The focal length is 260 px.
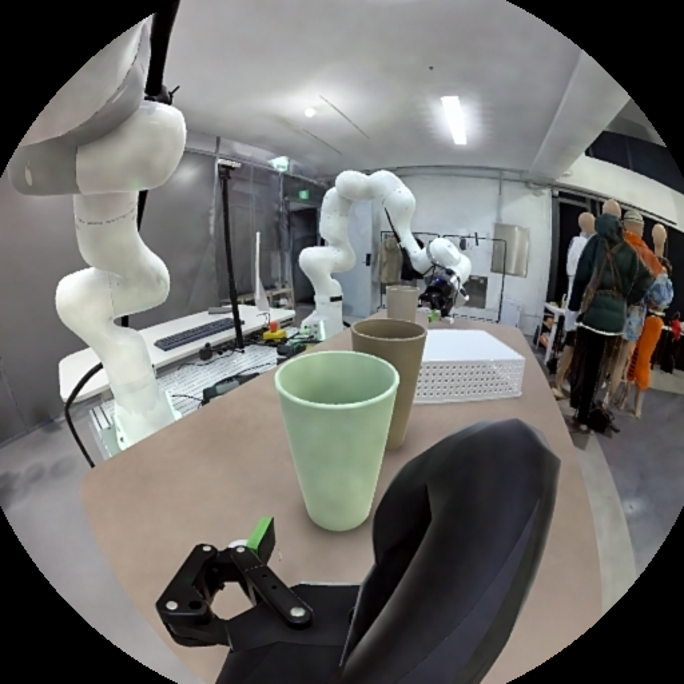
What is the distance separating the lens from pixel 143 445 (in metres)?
0.289

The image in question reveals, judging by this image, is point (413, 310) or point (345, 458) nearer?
point (345, 458)

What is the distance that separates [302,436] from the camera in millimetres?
160

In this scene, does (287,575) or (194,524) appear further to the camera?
(194,524)

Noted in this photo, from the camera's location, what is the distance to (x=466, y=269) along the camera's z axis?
79.4cm

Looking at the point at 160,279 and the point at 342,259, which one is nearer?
the point at 160,279

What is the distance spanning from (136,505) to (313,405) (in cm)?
27.1

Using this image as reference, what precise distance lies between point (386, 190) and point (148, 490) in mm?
964

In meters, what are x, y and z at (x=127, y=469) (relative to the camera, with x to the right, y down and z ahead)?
(-0.289, 0.172, 0.238)

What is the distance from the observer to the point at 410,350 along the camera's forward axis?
26.2cm

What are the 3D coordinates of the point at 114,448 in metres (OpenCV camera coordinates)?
(-0.530, 0.247, 0.408)

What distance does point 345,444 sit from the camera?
15.5cm

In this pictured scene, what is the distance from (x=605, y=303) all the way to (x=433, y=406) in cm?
174.3

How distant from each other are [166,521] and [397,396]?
295 millimetres

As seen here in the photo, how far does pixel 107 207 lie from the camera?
21.4 centimetres

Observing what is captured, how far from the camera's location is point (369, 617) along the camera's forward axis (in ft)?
0.082

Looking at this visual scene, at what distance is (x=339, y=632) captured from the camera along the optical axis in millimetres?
52
